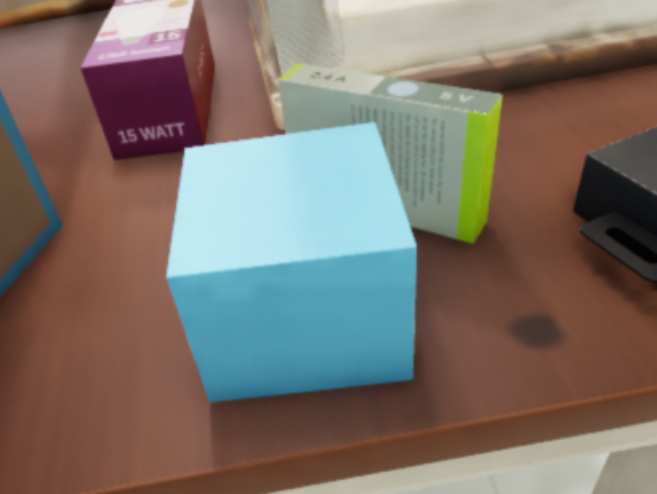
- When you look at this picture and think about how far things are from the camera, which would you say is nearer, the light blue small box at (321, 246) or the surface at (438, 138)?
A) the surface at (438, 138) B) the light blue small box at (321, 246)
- B
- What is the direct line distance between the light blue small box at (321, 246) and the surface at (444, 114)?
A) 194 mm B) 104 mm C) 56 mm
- B
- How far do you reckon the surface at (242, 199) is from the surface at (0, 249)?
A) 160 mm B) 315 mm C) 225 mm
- A
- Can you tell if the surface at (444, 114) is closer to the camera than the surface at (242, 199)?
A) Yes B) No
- B
